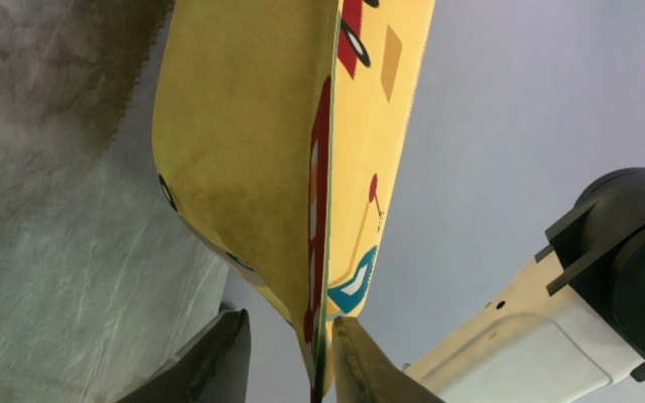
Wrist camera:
Between the spot at column 161, row 94 and the spot at column 489, row 326, the one closer to the camera is the spot at column 161, row 94.
Between the spot at column 132, row 293 and the spot at column 360, row 396, the one closer to the camera is the spot at column 360, row 396.
Between the spot at column 509, row 359 and the spot at column 133, row 365, the one closer to the camera is the spot at column 509, row 359.
Seen from the camera, the spot at column 550, row 391 lies at a depth of 30.0 centimetres.
